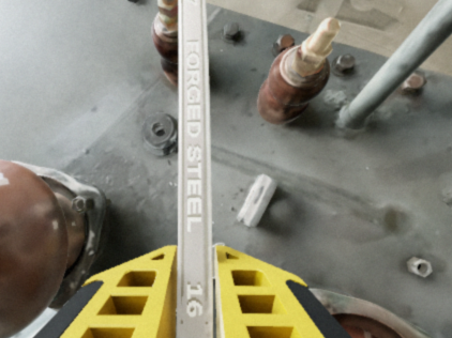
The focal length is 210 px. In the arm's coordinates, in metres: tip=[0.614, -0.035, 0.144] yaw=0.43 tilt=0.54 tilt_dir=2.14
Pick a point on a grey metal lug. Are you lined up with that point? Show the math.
Grey metal lug: at (250, 216)
Spot straight below the gripper: (208, 214)
Gap right in the picture ≈ 0.039 m
Gap up in the picture ≈ 0.004 m
Picture right, in the arm's axes = (cos(yaw), sin(yaw)) = (cos(0.43), sin(0.43)) = (0.909, 0.417)
Picture up, in the arm's axes = (-sin(yaw), cos(yaw)) = (-0.417, 0.909)
Move = gap right · picture right + gap up · picture up = 0.039 · (0.909, 0.417) + 0.004 · (-0.417, 0.909) = (0.034, 0.020) m
New position = tip + move = (0.614, -0.035) + (0.034, 0.020) = (0.648, -0.015) m
Length of the move = √(0.034² + 0.020²) = 0.039 m
Lined up (within 0.02 m)? 0.039 ≥ 0.02, so no
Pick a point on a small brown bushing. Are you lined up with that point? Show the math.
Small brown bushing: at (311, 66)
Spot straight below the gripper: (208, 214)
Gap right in the picture ≈ 0.077 m
Gap up in the picture ≈ 0.119 m
Picture right, in the arm's axes = (cos(yaw), sin(yaw)) = (cos(0.43), sin(0.43)) = (0.909, 0.417)
Picture up, in the arm's axes = (-sin(yaw), cos(yaw)) = (-0.417, 0.909)
Move = gap right · picture right + gap up · picture up = 0.077 · (0.909, 0.417) + 0.119 · (-0.417, 0.909) = (0.020, 0.140) m
New position = tip + move = (0.614, -0.035) + (0.020, 0.140) = (0.634, 0.105) m
Length of the move = √(0.020² + 0.140²) = 0.141 m
Lined up (within 0.02 m)? 0.141 ≥ 0.02, so no
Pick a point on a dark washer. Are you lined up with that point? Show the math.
Dark washer: at (168, 126)
Spot straight below the gripper: (208, 214)
Gap right in the picture ≈ -0.045 m
Gap up in the picture ≈ 0.100 m
Picture right, in the arm's axes = (cos(yaw), sin(yaw)) = (cos(0.43), sin(0.43)) = (0.909, 0.417)
Picture up, in the arm's axes = (-sin(yaw), cos(yaw)) = (-0.417, 0.909)
Move = gap right · picture right + gap up · picture up = -0.045 · (0.909, 0.417) + 0.100 · (-0.417, 0.909) = (-0.083, 0.072) m
New position = tip + move = (0.614, -0.035) + (-0.083, 0.072) = (0.531, 0.037) m
Length of the move = √((-0.083)² + 0.072²) = 0.110 m
Lined up (within 0.02 m)? 0.110 ≥ 0.02, so no
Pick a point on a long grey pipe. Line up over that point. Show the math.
Long grey pipe: at (404, 62)
Spot straight below the gripper: (208, 214)
Gap right in the picture ≈ 0.162 m
Gap up in the picture ≈ 0.133 m
Picture right, in the arm's axes = (cos(yaw), sin(yaw)) = (cos(0.43), sin(0.43)) = (0.909, 0.417)
Picture up, in the arm's axes = (-sin(yaw), cos(yaw)) = (-0.417, 0.909)
Move = gap right · picture right + gap up · picture up = 0.162 · (0.909, 0.417) + 0.133 · (-0.417, 0.909) = (0.092, 0.188) m
New position = tip + move = (0.614, -0.035) + (0.092, 0.188) = (0.706, 0.153) m
Length of the move = √(0.092² + 0.188²) = 0.209 m
Lined up already (within 0.02 m)? 0.209 ≥ 0.02, so no
